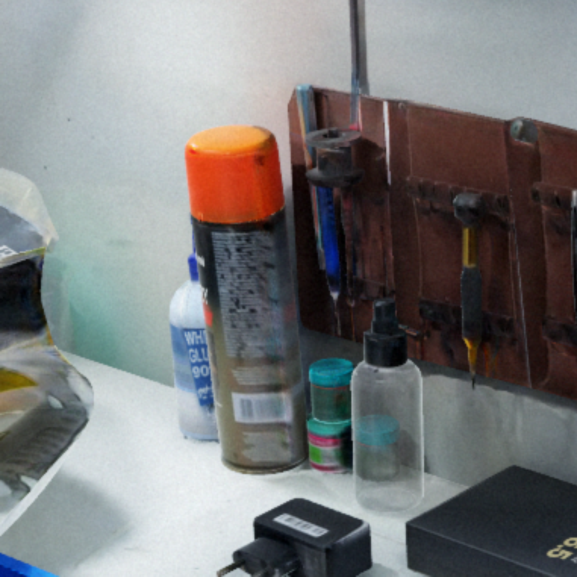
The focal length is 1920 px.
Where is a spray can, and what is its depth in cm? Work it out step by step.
Location: (264, 356)
Endpoints: (207, 347), (298, 336)
Size in the image = √((298 − 207)² + (347 − 336)²) = 92 px
True size ≈ 5.4 cm
Distance = focal length × true size ÷ size in the image = 1920 × 5.4 ÷ 92 = 112.7 cm
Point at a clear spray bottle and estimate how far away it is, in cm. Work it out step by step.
Location: (396, 465)
Endpoints: (386, 368), (389, 513)
Size in the image = √((389 − 386)² + (513 − 368)²) = 145 px
True size ≈ 8.5 cm
Distance = focal length × true size ÷ size in the image = 1920 × 8.5 ÷ 145 = 112.6 cm
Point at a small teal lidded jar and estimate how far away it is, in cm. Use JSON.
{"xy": [336, 455], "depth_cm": 114.9}
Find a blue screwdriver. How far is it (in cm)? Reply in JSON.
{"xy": [330, 229], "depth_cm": 112.2}
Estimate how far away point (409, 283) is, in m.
1.106
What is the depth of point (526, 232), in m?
1.033
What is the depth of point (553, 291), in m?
1.036
